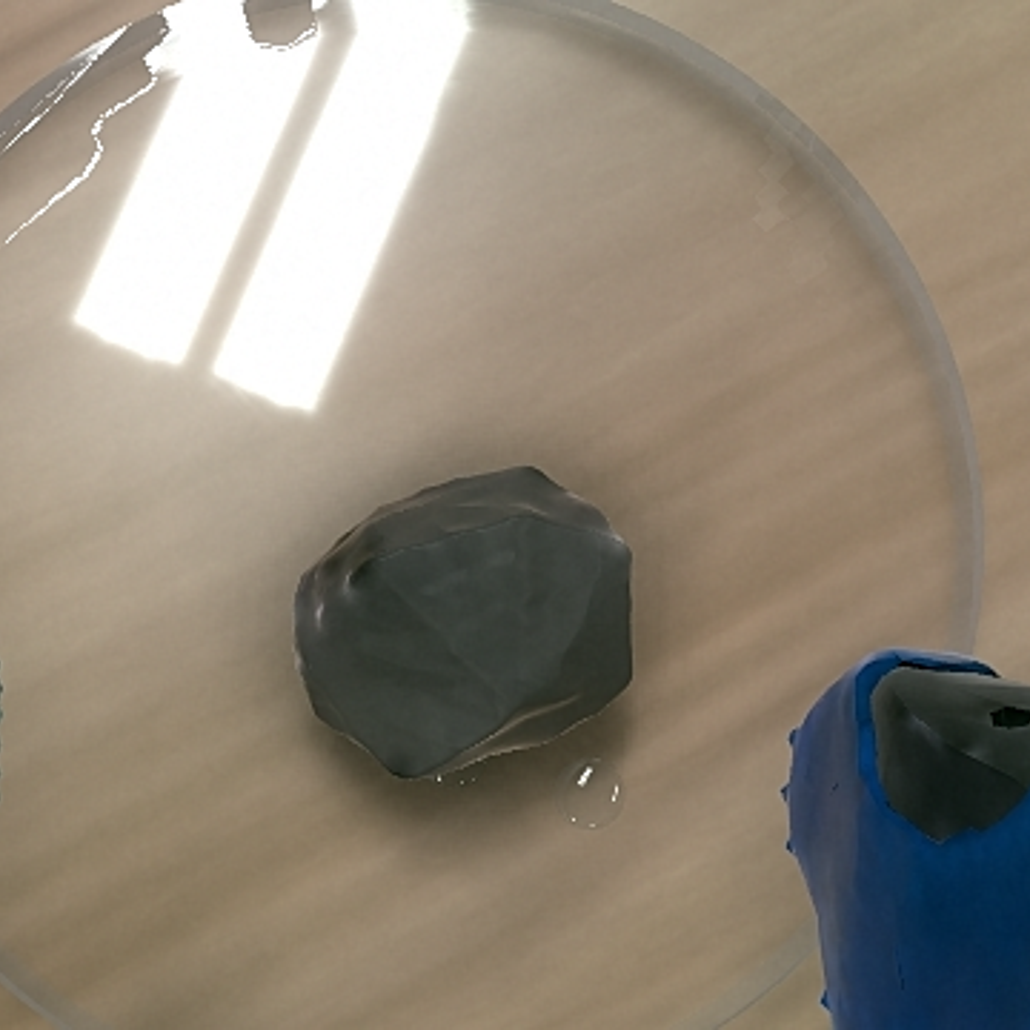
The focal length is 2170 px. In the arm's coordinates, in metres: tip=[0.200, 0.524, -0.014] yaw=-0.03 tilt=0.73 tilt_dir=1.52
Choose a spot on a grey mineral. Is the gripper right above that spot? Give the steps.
Grey mineral: at (513, 645)
Where the gripper would land: (440, 725)
Gap right in the image ≈ 0.005 m
Gap up in the image ≈ 0.006 m
Image right, in the arm's axes = (cos(yaw), sin(yaw)) = (cos(-0.03), sin(-0.03)) = (1.000, -0.030)
Image up, in the arm's axes = (-sin(yaw), cos(yaw)) = (0.030, 1.000)
Move = gap right · image right + gap up · image up = 0.005 · (1.000, -0.030) + 0.006 · (0.030, 1.000) = (0.005, 0.006) m
Target = tip + move = (0.200, 0.524) + (0.005, 0.006) = (0.205, 0.530) m
Length of the move = √(0.005² + 0.006²) = 0.008 m
Lined up (within 0.02 m)? 0.008 < 0.02, so yes
